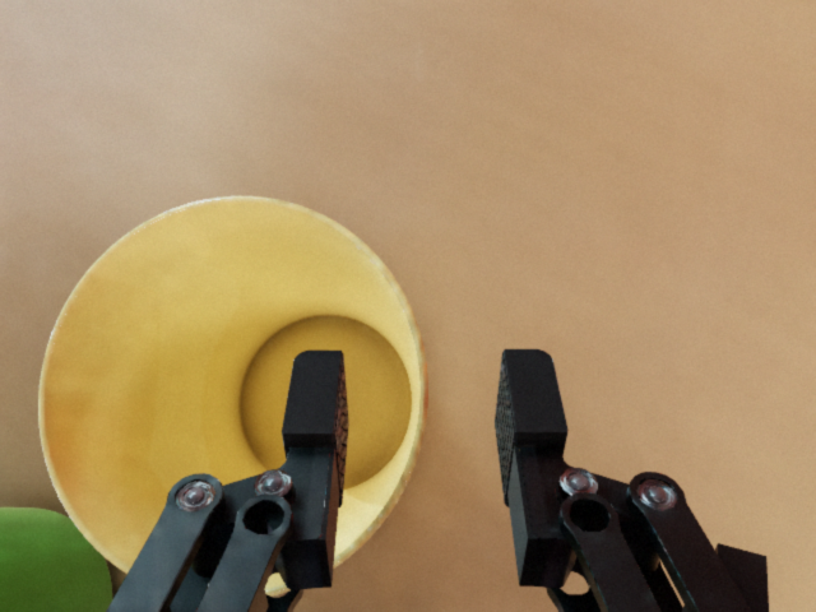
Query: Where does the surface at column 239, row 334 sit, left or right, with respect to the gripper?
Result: The surface at column 239, row 334? left.
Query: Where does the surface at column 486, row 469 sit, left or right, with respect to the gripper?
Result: The surface at column 486, row 469? right.
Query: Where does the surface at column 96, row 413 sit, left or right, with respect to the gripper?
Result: The surface at column 96, row 413? left.
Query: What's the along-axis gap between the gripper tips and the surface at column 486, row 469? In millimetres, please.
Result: Roughly 46 millimetres.
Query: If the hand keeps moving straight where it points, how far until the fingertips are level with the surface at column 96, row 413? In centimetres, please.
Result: About 1.9 centimetres along the axis.
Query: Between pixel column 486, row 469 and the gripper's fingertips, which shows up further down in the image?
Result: In the image, pixel column 486, row 469 appears further down.
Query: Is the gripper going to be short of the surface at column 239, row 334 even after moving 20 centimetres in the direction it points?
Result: No
